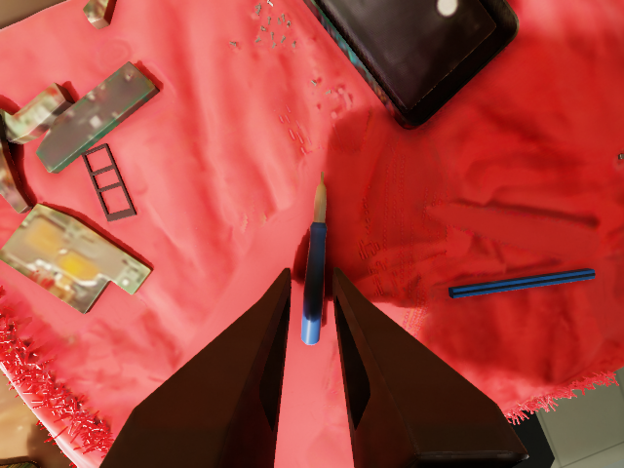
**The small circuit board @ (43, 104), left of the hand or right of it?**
left

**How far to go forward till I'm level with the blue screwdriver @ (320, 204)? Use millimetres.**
16

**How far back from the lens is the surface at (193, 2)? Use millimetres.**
101

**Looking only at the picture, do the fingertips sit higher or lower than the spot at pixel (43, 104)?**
lower

